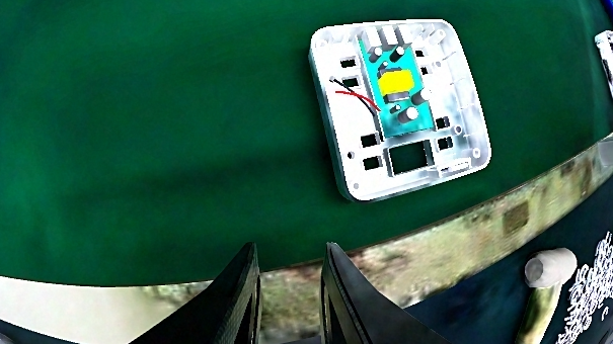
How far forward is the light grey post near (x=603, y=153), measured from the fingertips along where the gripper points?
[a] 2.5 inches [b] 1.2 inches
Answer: [a]
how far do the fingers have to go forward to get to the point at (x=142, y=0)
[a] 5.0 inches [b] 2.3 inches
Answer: [a]
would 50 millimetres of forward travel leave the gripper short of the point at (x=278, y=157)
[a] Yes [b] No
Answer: [a]
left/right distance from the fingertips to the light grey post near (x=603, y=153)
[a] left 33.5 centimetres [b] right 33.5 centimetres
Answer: [b]
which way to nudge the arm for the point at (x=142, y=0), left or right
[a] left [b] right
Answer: [a]
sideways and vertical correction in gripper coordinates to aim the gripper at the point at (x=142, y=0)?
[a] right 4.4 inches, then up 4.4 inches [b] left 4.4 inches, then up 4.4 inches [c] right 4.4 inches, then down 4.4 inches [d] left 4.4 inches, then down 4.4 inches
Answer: [b]
